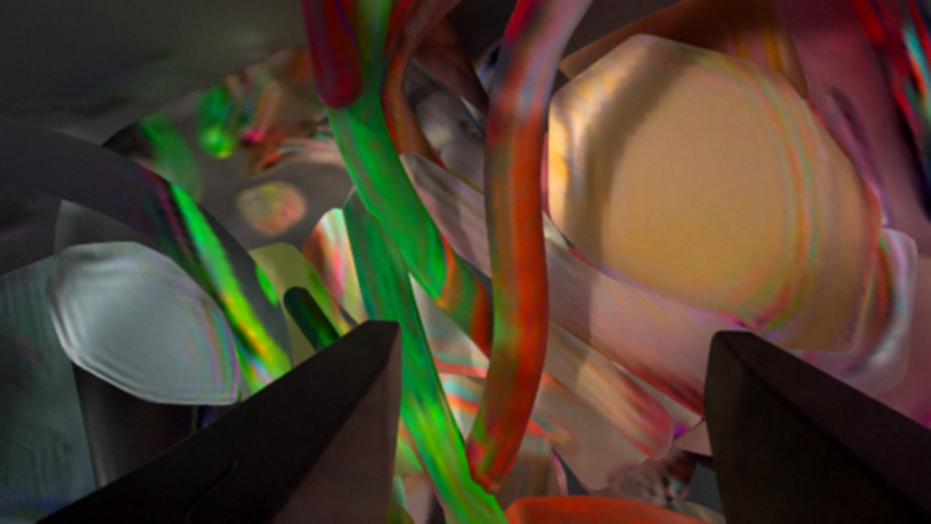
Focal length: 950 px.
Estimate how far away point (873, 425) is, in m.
0.08
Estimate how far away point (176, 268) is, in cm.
18.3
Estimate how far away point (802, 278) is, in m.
0.16
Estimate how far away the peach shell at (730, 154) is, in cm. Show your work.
Physical size: about 4.7 cm
Edge pixels: (670, 301), (767, 65)
Size in the image = sqrt((767 - 670)^2 + (301 - 65)^2) = 255 px
Distance from the camera = focal length * physical size / size in the image = 950 * 4.7 / 255 = 17.5 cm
